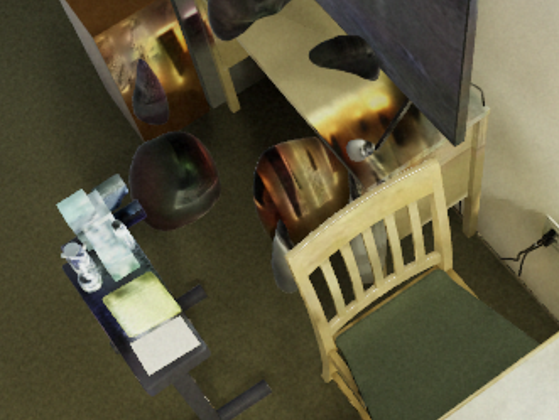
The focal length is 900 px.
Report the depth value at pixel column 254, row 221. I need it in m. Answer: Measured from the camera, pixel column 254, row 221 is 3.08 meters away.
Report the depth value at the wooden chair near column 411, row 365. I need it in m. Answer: Measured from the camera, the wooden chair near column 411, row 365 is 2.28 meters away.
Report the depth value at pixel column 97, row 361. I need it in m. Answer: Measured from the camera, pixel column 97, row 361 is 2.91 meters away.
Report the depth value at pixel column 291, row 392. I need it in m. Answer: Measured from the camera, pixel column 291, row 392 is 2.77 meters away.
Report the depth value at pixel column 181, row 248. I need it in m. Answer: Measured from the camera, pixel column 181, row 248 is 3.07 meters away.
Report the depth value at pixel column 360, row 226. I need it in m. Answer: Measured from the camera, pixel column 360, row 226 is 2.09 meters away.
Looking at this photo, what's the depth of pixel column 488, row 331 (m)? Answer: The depth at pixel column 488, row 331 is 2.29 meters.
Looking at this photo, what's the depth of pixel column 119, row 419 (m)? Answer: The z-distance from the camera to pixel column 119, row 419 is 2.80 meters.
